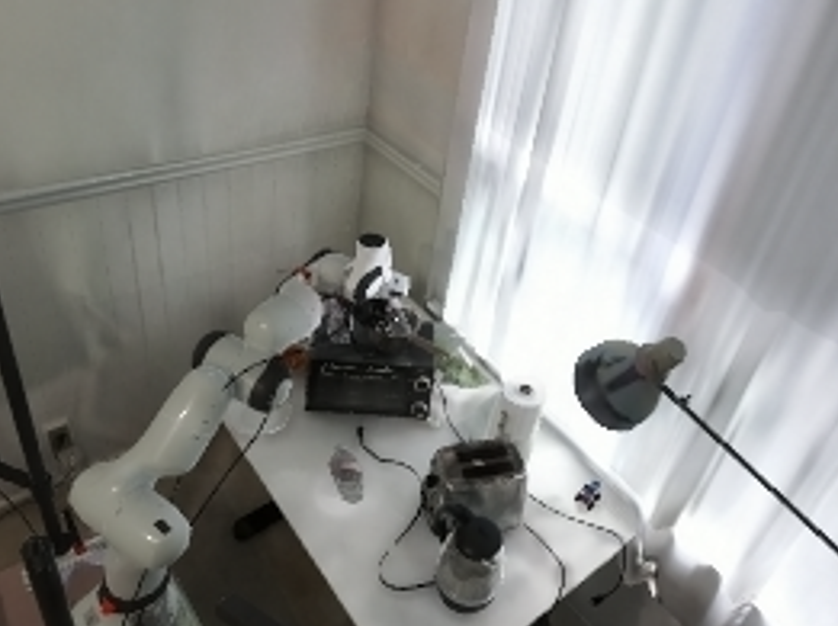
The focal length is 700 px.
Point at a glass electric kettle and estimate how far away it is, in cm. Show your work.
Location: (476, 585)
Endpoints: (468, 511), (468, 613)
Span in pixels = 613 - 511 = 102 px
True span: about 22.7 cm
Depth = focal length * true span / span in pixels = 700 * 22.7 / 102 = 155.8 cm
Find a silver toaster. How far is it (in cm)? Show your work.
Location: (480, 476)
Endpoints: (421, 489), (526, 484)
Span in pixels = sqrt((526 - 421)^2 + (489 - 484)^2) = 105 px
True span: about 27.8 cm
Depth = focal length * true span / span in pixels = 700 * 27.8 / 105 = 185.3 cm
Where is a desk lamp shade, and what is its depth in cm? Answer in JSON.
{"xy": [630, 377], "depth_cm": 149.0}
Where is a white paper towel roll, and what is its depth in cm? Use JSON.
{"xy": [524, 399], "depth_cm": 183.2}
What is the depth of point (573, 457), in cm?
205.7
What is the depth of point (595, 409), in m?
1.496
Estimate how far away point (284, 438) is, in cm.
194.6
